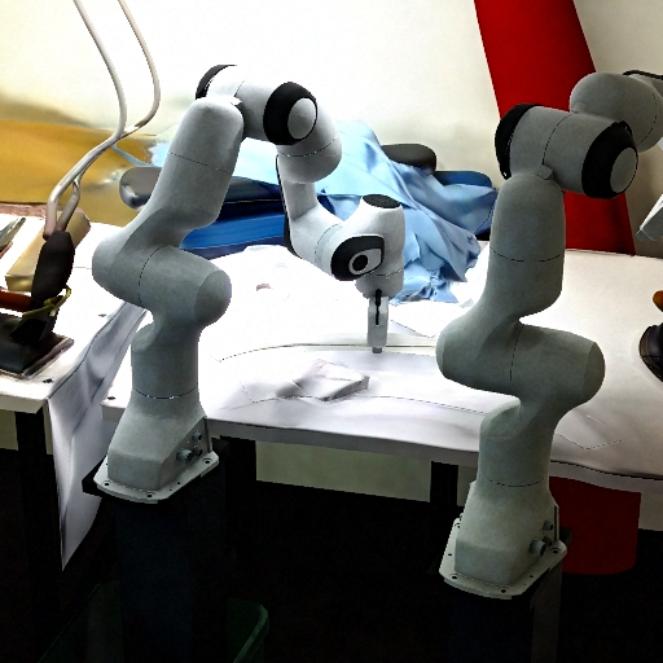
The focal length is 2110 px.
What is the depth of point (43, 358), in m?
3.72
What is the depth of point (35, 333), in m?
3.67
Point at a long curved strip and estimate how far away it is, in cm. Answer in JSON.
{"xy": [209, 360], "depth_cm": 382.9}
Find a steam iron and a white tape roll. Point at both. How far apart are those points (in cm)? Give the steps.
Steam iron: pixel (17, 346), depth: about 369.1 cm
White tape roll: pixel (250, 288), depth: about 403.4 cm
Offset in the image plane: about 41.0 cm
Depth offset = 403.4 - 369.1 = 34.3 cm
Straight-line distance = sqrt(offset in the image plane^2 + depth offset^2) = sqrt(41.0^2 + 34.3^2) = 53.5 cm
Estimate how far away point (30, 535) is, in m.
3.94
